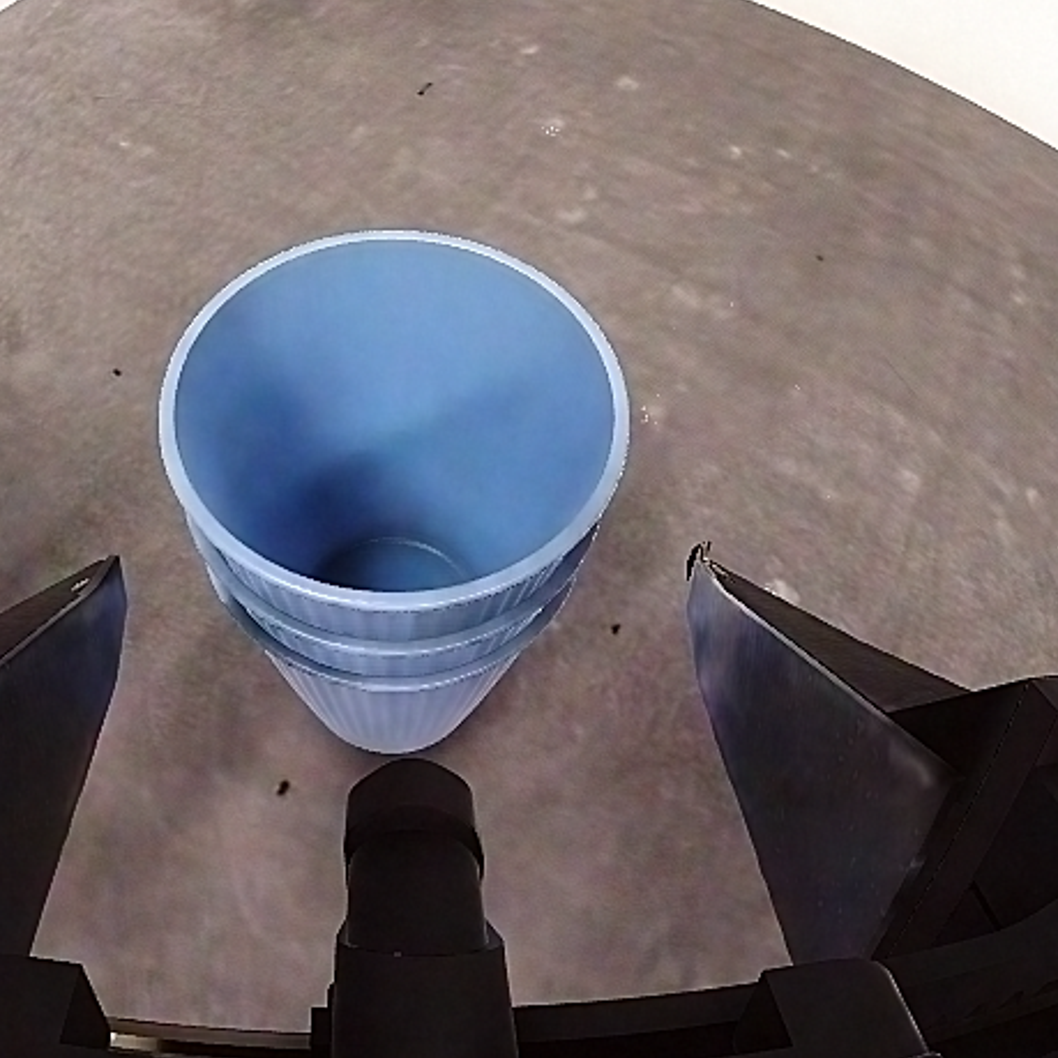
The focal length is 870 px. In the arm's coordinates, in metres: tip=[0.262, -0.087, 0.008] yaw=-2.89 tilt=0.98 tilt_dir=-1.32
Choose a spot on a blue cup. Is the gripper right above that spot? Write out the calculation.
Blue cup: at (411, 420)
Spot straight below the gripper: (404, 635)
Error right in the picture ~ 0.002 m
Error up in the picture ~ 0.068 m
Picture right, in the arm's axes = (cos(yaw), sin(yaw)) = (cos(-2.89), sin(-2.89)) = (-0.969, -0.249)
Picture up, in the arm's axes = (-sin(yaw), cos(yaw)) = (0.249, -0.969)
Move = error right * picture right + error up * picture up = 0.002 * (-0.969, -0.249) + 0.068 * (0.249, -0.969) = (0.015, -0.066) m
New position = tip + move = (0.262, -0.087) + (0.015, -0.066) = (0.277, -0.153) m
Distance to move = sqrt(0.015**2 + (-0.066)**2) = 0.068 m
Lined up (within 0.02 m)? 0.068 >= 0.02, so no
